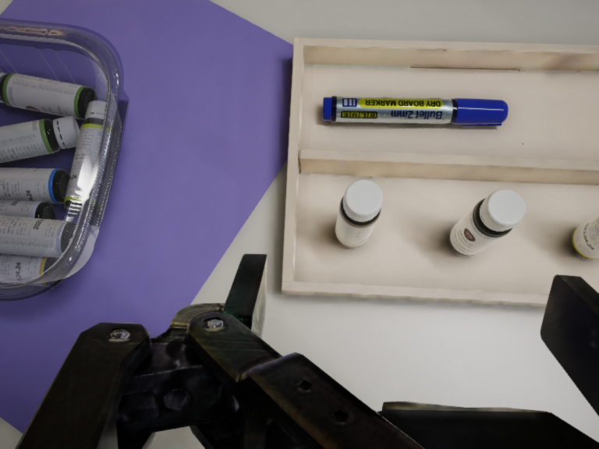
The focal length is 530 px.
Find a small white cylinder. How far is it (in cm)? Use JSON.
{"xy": [462, 238], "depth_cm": 33.4}
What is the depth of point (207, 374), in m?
0.109
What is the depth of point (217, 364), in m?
0.100
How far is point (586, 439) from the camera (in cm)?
9.0
